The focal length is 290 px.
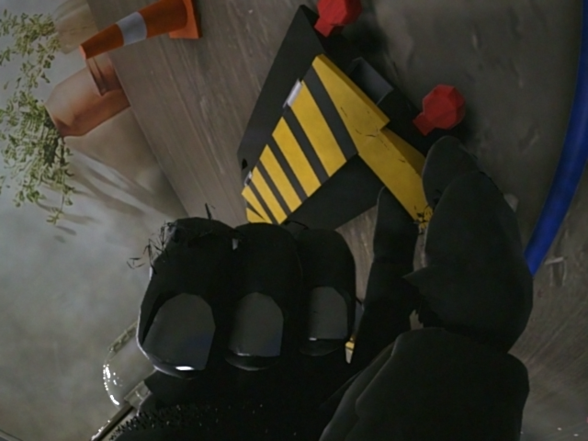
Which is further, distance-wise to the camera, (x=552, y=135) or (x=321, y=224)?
(x=321, y=224)

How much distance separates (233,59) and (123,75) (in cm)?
25.3

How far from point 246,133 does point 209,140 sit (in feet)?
0.292

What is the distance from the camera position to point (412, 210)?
106 millimetres

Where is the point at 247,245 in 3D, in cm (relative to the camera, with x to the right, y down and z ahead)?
(-1.0, 0.6, 6.4)

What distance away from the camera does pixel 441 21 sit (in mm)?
78

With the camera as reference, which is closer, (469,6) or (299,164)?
(469,6)

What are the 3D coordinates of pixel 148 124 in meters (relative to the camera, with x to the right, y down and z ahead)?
(-0.199, -0.131, 0.351)

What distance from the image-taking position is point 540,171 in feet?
0.279

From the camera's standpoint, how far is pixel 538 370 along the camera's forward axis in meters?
0.140

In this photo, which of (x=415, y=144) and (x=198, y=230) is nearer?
(x=198, y=230)

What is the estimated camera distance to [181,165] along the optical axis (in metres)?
0.356

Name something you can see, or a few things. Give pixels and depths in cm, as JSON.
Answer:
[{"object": "cone", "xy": [175, 15], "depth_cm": 14.7}]

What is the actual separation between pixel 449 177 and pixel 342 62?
0.181 ft

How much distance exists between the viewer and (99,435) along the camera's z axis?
237 millimetres

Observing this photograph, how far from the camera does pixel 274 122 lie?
0.141 metres

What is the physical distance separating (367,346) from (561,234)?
0.099 m

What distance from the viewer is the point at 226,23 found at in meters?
0.146
